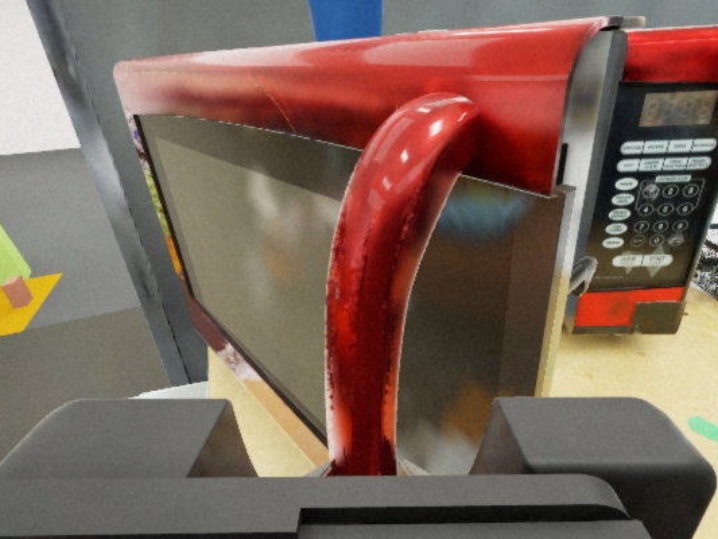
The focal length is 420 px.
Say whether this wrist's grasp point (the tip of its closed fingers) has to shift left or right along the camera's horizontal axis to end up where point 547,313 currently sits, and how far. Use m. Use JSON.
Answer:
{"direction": "right", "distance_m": 0.046}

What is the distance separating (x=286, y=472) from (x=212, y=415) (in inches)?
12.29

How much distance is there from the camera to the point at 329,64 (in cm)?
13.1

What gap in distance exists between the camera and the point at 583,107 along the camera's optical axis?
0.093 meters

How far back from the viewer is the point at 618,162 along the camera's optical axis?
32.3cm

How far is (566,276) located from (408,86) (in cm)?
7.1

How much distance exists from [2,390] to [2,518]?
2.025 m

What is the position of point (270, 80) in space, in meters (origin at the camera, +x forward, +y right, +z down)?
(0.160, -0.033, -0.071)

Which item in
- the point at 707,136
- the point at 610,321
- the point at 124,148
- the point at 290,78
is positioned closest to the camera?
the point at 290,78

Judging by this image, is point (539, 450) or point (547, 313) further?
point (547, 313)

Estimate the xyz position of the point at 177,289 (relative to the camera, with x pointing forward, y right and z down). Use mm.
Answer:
(903, -379, 41)

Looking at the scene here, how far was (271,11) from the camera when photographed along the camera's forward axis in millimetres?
750

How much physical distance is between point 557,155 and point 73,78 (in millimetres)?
845

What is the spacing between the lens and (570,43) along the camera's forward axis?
7.6 cm

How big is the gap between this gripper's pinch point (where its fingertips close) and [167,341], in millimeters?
895

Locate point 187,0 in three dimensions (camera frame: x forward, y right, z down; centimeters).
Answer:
(71.0, -28.0, -44.4)

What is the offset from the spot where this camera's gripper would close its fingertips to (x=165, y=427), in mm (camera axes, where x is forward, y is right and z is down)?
(-104, -22, -55)

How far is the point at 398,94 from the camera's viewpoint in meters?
0.111

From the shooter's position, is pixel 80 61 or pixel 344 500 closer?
pixel 344 500

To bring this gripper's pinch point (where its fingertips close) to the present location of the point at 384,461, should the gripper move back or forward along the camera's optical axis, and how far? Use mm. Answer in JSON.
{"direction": "back", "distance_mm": 35}

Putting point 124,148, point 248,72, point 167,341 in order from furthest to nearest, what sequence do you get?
point 167,341
point 124,148
point 248,72

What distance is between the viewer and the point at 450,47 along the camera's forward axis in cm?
9.7

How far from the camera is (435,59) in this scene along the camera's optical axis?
0.327 feet

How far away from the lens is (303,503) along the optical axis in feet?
0.116

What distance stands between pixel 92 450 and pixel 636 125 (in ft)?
1.252

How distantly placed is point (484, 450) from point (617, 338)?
46.1cm
